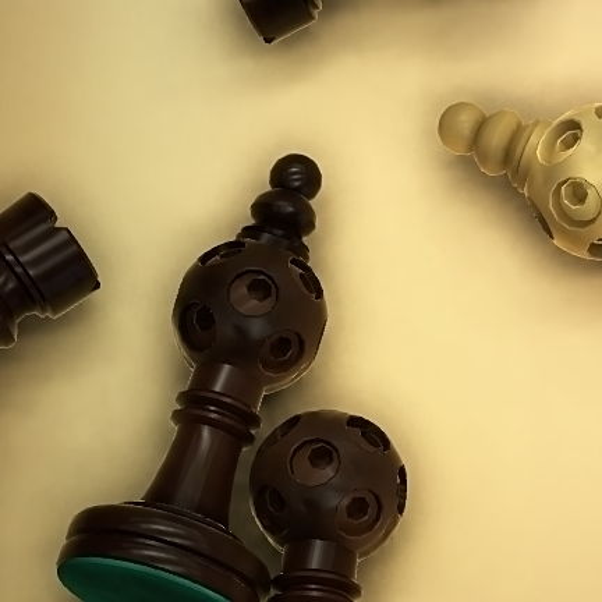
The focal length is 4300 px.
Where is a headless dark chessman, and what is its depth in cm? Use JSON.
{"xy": [310, 513], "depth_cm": 58.1}
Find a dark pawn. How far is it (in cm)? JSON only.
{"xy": [269, 339], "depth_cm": 59.0}
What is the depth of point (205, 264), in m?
0.597
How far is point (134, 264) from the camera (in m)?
0.613
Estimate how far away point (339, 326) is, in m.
0.609
